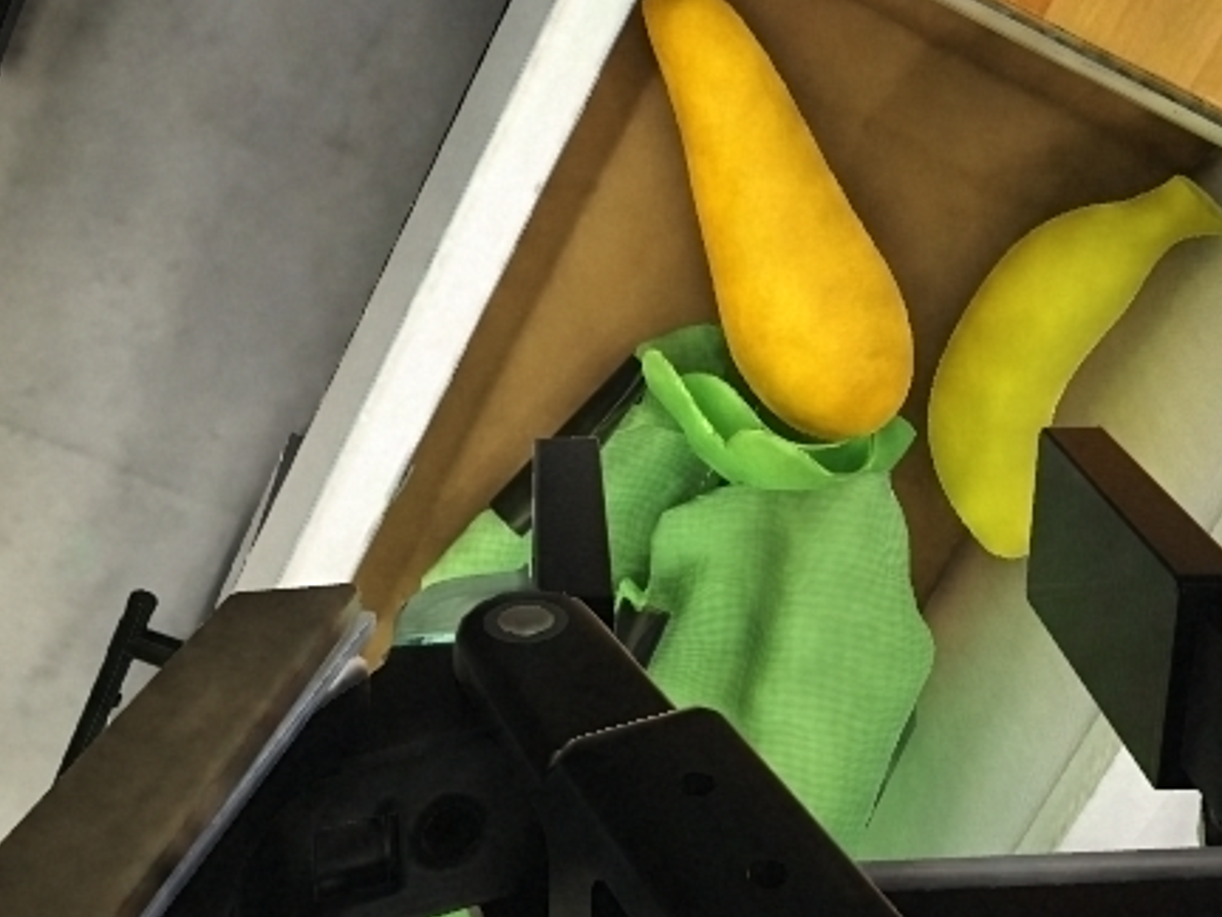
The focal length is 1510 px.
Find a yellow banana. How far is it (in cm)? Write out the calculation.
Position in the image: (985, 372)
Opposite edges: (951, 503), (1144, 192)
Apparent span = sqrt((1144 - 951)^2 + (503 - 192)^2) = 366 px
Real span ≈ 8.4 cm
Depth = focal length * real span / apparent span = 1510 * 8.4 / 366 = 34.7 cm
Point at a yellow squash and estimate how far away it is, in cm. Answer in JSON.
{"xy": [818, 298], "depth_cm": 31.3}
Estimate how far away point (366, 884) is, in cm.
11.4
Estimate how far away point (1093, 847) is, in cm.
29.7
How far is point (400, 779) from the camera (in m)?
0.112
